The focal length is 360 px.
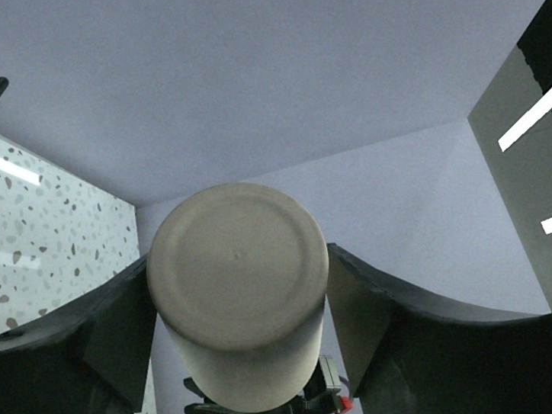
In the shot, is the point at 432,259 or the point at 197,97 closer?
the point at 197,97

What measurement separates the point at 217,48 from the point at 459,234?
0.71 meters

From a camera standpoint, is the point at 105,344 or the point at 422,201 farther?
the point at 422,201

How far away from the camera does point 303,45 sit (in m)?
0.58

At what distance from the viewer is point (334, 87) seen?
0.70 meters

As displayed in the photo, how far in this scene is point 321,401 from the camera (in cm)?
41.1

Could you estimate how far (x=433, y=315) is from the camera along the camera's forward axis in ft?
0.24

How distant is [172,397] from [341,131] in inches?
31.18

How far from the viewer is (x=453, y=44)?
66.7 cm

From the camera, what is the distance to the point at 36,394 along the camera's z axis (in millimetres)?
62

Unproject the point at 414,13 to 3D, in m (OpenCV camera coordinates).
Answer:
(0.215, -0.302, 0.570)

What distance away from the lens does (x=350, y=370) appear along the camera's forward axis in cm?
12.1

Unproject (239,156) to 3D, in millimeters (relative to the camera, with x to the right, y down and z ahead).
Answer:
(-93, -124, 881)

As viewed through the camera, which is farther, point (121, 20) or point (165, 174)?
point (165, 174)

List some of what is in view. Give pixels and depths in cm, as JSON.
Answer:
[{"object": "beige cup", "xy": [222, 287], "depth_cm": 11.2}]

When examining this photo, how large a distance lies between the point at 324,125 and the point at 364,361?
2.526 ft

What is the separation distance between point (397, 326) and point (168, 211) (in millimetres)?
1004

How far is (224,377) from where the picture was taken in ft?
0.43
